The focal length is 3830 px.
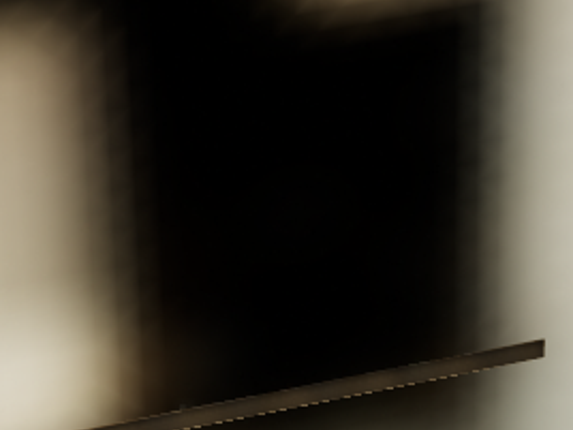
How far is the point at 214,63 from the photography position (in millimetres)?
3709

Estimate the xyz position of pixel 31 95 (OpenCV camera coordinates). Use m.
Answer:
(-0.244, -0.114, 3.665)

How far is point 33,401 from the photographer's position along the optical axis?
12.626 feet

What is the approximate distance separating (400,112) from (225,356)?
0.314 metres

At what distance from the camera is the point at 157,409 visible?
390.1cm

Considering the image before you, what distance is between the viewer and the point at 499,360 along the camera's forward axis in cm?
400.2

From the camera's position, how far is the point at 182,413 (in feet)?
12.833

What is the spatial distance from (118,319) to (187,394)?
4.96 inches

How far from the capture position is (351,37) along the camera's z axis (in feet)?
12.276

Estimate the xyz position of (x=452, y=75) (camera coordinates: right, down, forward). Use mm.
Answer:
(164, -138, 3801)

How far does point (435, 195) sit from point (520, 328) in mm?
206

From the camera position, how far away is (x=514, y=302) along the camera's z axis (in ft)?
13.027

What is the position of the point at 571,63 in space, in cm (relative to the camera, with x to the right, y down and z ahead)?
(28.6, -15.2, 383.8)

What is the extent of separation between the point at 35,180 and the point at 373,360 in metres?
0.448

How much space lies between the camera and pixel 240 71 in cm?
372.3

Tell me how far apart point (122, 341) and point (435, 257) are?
13.09 inches

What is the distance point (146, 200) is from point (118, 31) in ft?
0.640

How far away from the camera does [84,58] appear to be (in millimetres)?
3662
